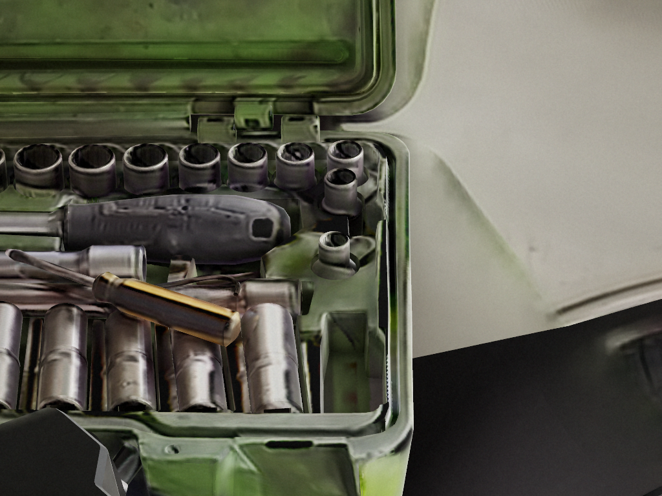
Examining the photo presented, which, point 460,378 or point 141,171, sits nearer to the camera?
point 141,171

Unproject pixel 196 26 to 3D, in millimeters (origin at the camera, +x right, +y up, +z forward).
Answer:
(-71, 116, 1398)

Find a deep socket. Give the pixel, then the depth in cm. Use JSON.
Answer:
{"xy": [72, 341], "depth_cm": 125.9}

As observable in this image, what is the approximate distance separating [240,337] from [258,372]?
0.034m

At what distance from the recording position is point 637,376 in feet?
4.921

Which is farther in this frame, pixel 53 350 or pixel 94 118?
pixel 94 118

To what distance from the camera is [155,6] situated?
1.395 meters

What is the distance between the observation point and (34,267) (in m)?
1.312

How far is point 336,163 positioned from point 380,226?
0.053m

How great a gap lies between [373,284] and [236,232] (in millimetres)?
80

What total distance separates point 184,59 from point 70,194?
0.097 m

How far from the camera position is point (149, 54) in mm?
1394

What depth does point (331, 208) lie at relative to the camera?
1350 millimetres

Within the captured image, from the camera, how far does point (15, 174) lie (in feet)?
4.473

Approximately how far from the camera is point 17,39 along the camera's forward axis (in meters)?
1.399

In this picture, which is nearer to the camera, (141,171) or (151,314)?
(151,314)

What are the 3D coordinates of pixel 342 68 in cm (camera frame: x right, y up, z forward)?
(0.6, 9.5, 140.3)

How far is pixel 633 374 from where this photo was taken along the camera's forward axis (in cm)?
150.0
